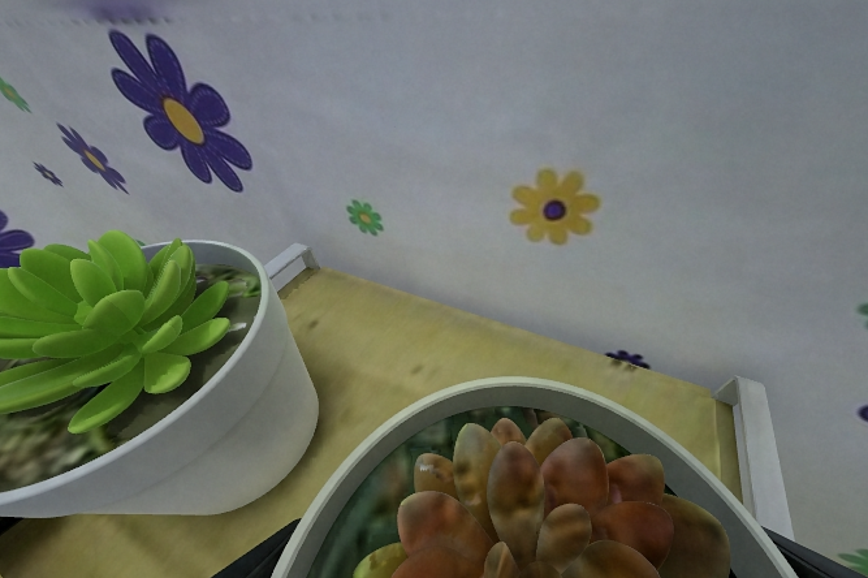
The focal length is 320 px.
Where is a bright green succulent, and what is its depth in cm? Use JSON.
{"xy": [215, 388], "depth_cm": 8.8}
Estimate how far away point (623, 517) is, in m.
0.051
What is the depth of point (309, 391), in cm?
15.2
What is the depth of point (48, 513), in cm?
8.0
